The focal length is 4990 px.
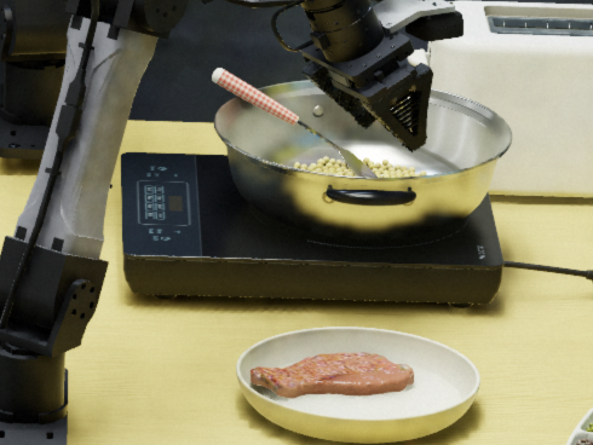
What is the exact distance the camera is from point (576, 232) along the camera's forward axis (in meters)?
4.757

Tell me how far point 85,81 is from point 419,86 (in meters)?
0.386

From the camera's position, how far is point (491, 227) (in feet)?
15.118

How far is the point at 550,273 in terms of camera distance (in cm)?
465.0

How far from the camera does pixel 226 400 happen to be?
4324 mm

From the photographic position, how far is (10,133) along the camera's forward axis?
15.949 feet

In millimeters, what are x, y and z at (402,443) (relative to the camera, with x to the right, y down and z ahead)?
(90, 188, 4254)

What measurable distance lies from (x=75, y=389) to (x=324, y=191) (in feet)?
1.075

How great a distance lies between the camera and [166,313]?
14.795 ft

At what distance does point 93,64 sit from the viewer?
4.156 m

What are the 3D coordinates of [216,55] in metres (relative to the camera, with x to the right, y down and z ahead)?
(-0.086, -0.179, 5.327)

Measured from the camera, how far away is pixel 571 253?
4704mm

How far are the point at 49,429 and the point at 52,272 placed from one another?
0.133 meters

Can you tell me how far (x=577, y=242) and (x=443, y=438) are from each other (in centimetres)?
51.3
